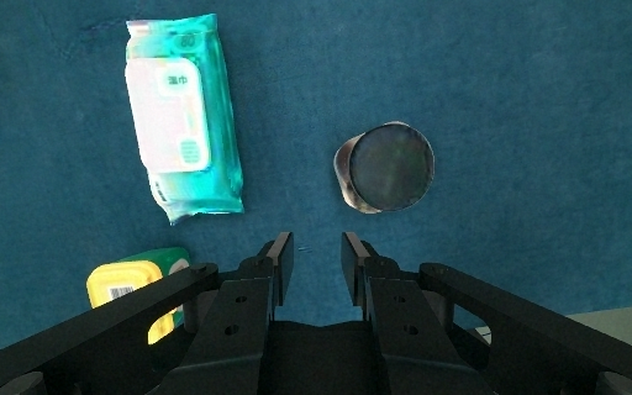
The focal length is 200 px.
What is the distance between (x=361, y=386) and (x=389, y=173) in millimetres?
141

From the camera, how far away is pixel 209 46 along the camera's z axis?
199 mm

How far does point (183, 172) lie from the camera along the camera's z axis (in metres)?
0.211

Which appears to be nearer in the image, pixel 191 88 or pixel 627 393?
pixel 627 393

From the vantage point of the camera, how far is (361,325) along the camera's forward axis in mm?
48

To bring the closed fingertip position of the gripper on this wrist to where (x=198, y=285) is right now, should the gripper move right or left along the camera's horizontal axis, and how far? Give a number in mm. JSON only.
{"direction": "left", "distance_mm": 37}

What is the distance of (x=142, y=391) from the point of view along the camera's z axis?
5.1 centimetres

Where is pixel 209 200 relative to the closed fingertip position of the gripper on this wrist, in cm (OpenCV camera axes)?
(-12.3, -2.8, 11.8)

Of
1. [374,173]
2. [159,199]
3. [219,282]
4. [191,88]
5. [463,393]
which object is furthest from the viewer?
[159,199]

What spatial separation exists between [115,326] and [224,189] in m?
0.187

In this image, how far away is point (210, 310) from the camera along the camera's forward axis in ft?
0.139

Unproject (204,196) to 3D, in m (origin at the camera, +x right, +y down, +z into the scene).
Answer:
(-0.123, -0.001, 0.225)

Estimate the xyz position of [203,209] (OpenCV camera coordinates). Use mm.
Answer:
(-131, 14, 237)

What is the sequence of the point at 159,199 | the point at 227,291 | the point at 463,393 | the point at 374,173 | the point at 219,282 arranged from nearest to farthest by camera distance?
1. the point at 463,393
2. the point at 227,291
3. the point at 219,282
4. the point at 374,173
5. the point at 159,199

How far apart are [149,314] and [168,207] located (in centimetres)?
23.0

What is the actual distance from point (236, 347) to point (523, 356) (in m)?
0.062

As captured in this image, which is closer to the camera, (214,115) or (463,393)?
(463,393)

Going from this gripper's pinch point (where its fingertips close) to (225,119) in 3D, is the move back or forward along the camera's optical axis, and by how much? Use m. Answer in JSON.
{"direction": "forward", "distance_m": 0.100}

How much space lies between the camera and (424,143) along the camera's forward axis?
0.152m

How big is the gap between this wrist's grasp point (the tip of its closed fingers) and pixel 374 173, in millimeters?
78

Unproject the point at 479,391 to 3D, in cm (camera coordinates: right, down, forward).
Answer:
(2.0, 2.3, 2.4)

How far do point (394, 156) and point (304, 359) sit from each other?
0.145m

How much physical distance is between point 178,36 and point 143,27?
0.046m

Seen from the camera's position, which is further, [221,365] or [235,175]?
[235,175]

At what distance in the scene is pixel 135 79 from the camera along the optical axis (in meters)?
0.193

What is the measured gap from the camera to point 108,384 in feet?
0.146

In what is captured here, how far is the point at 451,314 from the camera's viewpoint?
66mm
